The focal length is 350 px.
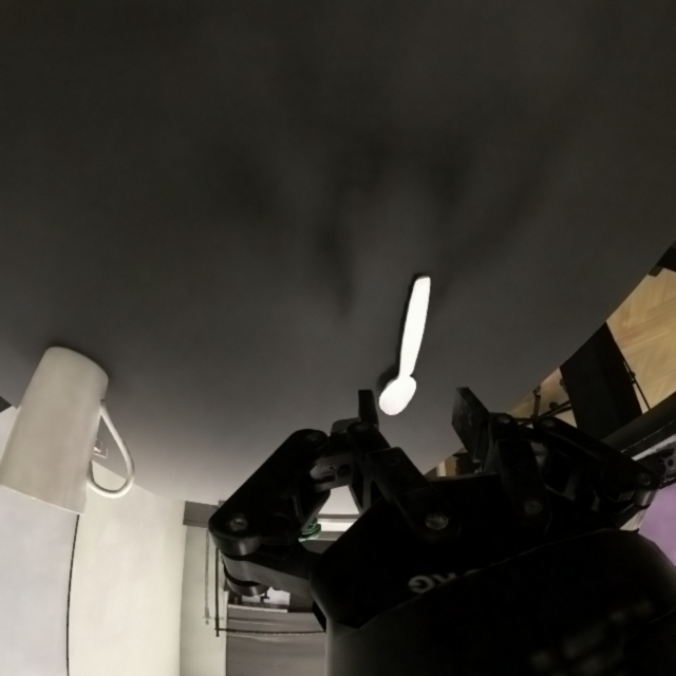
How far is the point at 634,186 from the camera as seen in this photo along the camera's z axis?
11.3 centimetres

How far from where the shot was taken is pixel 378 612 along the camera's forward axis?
0.172ft

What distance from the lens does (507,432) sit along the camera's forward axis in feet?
0.374

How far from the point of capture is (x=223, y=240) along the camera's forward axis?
0.154 metres

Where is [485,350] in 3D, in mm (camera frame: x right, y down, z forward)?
(104, 9, 230)

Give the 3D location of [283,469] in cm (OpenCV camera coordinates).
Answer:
(-1.7, 4.0, 10.0)

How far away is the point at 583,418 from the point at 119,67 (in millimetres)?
521

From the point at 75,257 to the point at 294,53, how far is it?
0.521 ft

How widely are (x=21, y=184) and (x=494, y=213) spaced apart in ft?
0.763

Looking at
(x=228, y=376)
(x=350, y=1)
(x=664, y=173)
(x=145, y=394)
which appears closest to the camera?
(x=350, y=1)

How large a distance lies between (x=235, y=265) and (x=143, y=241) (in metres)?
0.050

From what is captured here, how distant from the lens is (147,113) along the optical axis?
9.8 centimetres

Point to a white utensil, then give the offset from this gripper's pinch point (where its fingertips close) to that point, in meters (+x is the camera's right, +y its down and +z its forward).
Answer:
[401, 395], offset (0.014, 0.012, 0.104)

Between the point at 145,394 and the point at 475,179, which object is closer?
the point at 475,179

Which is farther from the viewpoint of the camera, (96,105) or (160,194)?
(160,194)

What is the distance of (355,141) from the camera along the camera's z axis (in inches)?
4.51

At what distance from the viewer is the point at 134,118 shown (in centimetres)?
9.9

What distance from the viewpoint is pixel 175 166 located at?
0.119m

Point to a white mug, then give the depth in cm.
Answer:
[70,400], 21.4 cm
